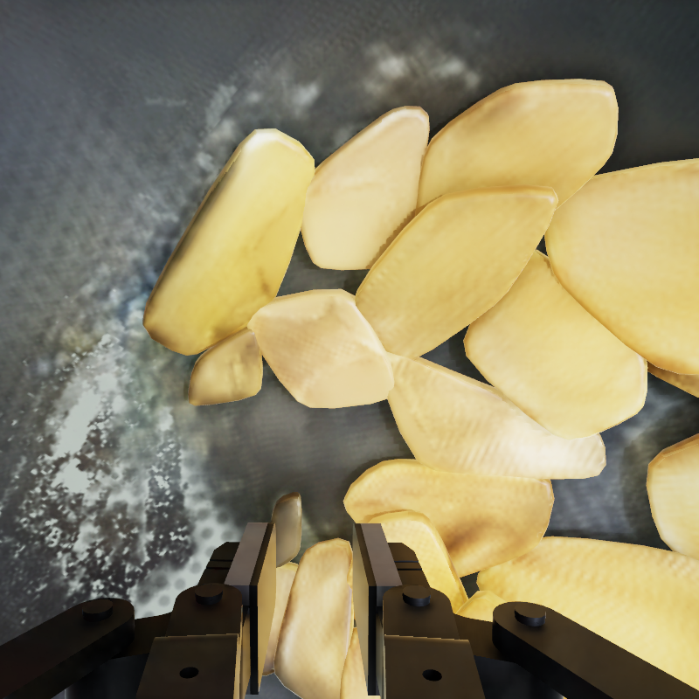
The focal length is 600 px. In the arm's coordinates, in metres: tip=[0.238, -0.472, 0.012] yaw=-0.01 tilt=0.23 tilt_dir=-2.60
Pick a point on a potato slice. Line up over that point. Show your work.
Potato slice: pixel (449, 259)
Going straight down, the gripper lands at: (347, 482)
Error right in the image ≈ 0.029 m
Error up in the image ≈ 0.074 m
Image right, in the arm's axes = (cos(yaw), sin(yaw)) = (cos(-0.01), sin(-0.01)) = (1.000, -0.010)
Image up, in the arm's axes = (-sin(yaw), cos(yaw)) = (0.010, 1.000)
Move = error right × image right + error up × image up = 0.029 × (1.000, -0.010) + 0.074 × (0.010, 1.000) = (0.030, 0.074) m
Goal = tip + move = (0.238, -0.472) + (0.030, 0.074) = (0.268, -0.398) m
Distance to move = √(0.030² + 0.074²) = 0.080 m
Already lined up (within 0.02 m)? 0.080 ≥ 0.02, so no
